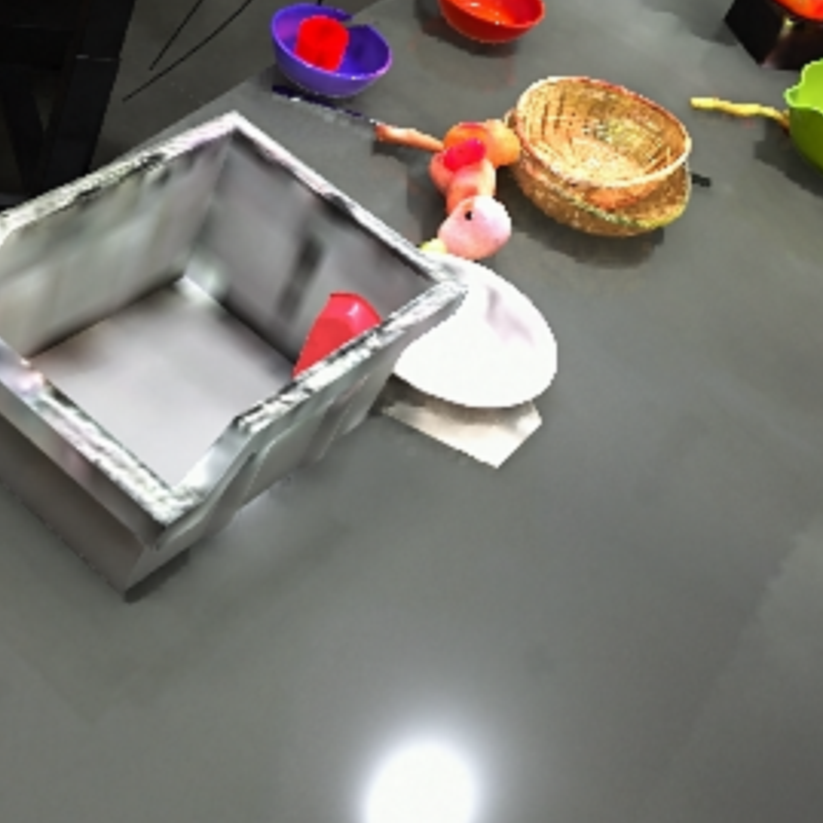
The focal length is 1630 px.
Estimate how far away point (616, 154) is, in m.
1.88
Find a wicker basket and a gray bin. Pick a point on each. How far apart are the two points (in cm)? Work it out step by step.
Wicker basket: pixel (561, 105), depth: about 184.8 cm
Gray bin: pixel (123, 319), depth: about 144.7 cm
Gap in the image plane: about 51.3 cm
Depth gap = 184.8 - 144.7 = 40.1 cm
Distance = sqrt(gap in the image plane^2 + depth gap^2) = sqrt(51.3^2 + 40.1^2) = 65.1 cm
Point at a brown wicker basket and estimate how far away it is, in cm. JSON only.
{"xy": [656, 212], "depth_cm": 181.2}
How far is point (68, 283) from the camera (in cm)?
135.2
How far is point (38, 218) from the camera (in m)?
1.26
